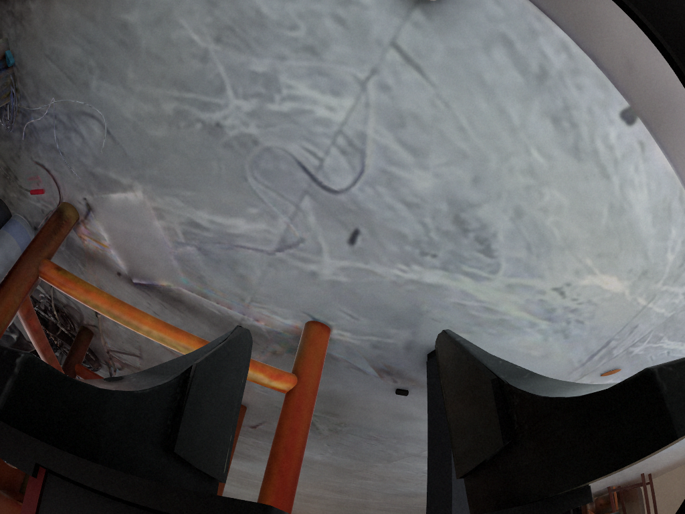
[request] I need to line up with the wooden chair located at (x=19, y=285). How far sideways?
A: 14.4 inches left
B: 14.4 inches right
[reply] A
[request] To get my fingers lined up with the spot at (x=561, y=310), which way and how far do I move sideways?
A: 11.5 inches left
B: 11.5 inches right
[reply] B
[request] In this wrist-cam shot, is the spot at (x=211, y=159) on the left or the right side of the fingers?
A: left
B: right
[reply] A
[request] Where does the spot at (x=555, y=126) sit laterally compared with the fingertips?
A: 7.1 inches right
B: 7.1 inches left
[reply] A
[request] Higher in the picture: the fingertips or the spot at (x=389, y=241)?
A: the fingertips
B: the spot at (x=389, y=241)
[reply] B
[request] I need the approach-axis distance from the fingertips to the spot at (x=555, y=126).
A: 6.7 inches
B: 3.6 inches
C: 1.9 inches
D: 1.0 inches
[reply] A
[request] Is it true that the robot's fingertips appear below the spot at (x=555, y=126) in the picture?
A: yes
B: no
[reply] A
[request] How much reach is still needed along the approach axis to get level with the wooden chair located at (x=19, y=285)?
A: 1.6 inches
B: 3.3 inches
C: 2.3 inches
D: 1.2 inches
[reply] B
